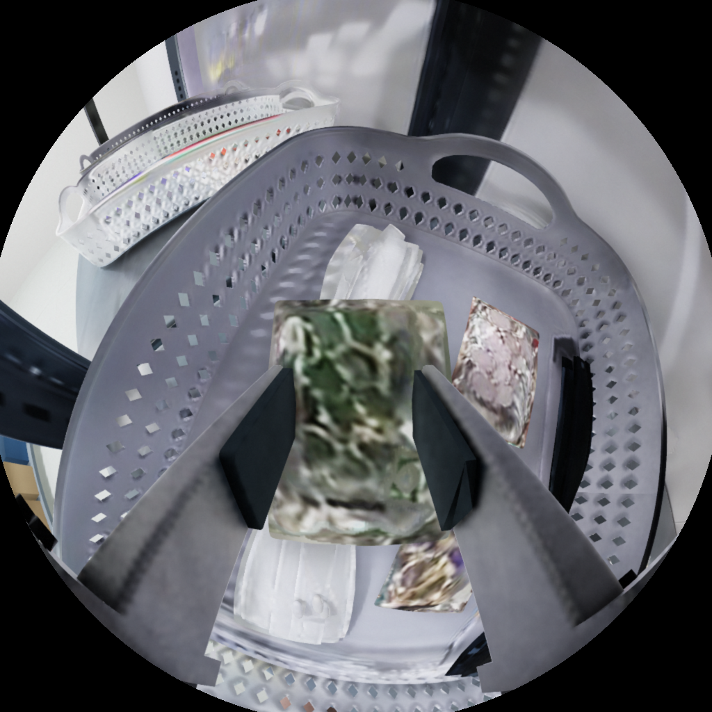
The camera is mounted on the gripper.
I'd like to know the distance between the white basket at x=192, y=173 and the spot at pixel x=535, y=465. I need it in mm.
Answer:
About 346 mm.
How far off is the grey basket at x=169, y=273 from the spot at pixel x=363, y=498? I need it in mm.
Answer:
About 105 mm.
Which of the grey basket at x=169, y=273 or the white basket at x=192, y=173 is the shorter distance from the camera?
Answer:
The grey basket.
Please give distance of the spot at pixel x=314, y=285 from the spot at pixel x=269, y=111. I need it in mm.
Answer:
About 398 mm.
How far back is the spot at pixel x=314, y=285 relative to the spot at pixel x=363, y=498, as seen by the camera? I need it in mm.
Answer:
About 79 mm.
Please tell me the depth of the spot at pixel x=535, y=465 as seen from the camera. I need it in mm.
Answer:
About 119 mm.
